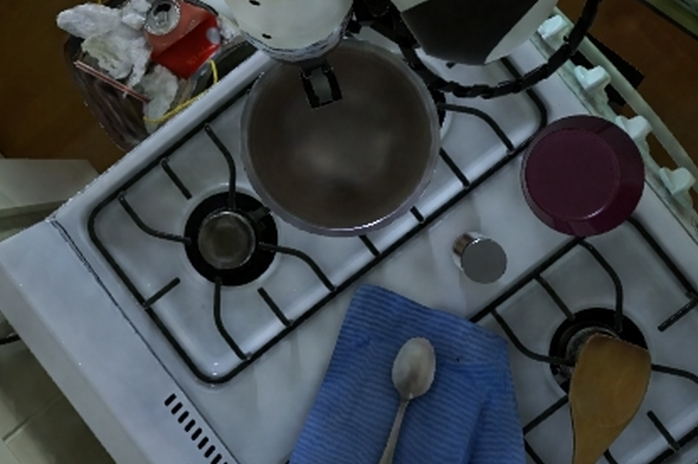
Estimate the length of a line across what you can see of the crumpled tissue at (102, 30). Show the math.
Real size ≈ 11.9 cm
Edge pixels: (76, 6), (144, 70)
Size in the image = √((144 - 76)² + (70 - 6)²) = 93 px
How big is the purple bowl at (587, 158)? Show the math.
Real size ≈ 12.0 cm
Edge pixels: (538, 131), (627, 219)
Size in the image = √((627 - 538)² + (219 - 131)²) = 125 px
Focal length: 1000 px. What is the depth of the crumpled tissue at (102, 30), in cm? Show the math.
Depth = focal length × real size / size in the image = 1000 × 11.9 / 93 = 128.0 cm
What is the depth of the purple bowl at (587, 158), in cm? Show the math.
Depth = focal length × real size / size in the image = 1000 × 12.0 / 125 = 96.0 cm
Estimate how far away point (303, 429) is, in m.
1.013
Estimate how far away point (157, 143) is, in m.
1.053
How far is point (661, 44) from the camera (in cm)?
192.5
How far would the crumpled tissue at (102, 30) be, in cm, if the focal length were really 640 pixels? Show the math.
Depth = focal length × real size / size in the image = 640 × 11.9 / 93 = 81.9 cm
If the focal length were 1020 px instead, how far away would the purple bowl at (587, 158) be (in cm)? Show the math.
Depth = focal length × real size / size in the image = 1020 × 12.0 / 125 = 97.9 cm
